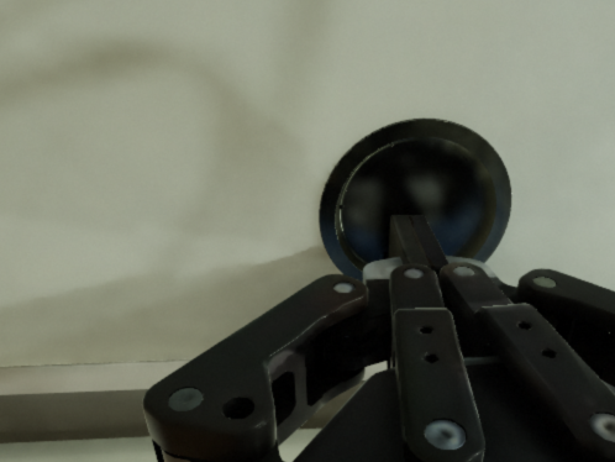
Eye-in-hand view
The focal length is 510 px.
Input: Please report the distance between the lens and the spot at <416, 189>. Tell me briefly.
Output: Approximately 166 mm.
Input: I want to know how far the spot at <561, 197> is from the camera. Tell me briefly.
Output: The spot at <561, 197> sits about 162 mm away.
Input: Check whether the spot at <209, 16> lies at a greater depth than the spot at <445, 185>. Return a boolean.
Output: false
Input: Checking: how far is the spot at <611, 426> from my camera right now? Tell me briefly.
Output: I'd estimate 74 mm.
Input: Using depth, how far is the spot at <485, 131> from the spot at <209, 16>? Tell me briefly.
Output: Estimated: 84 mm.
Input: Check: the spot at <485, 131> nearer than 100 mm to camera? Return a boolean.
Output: false
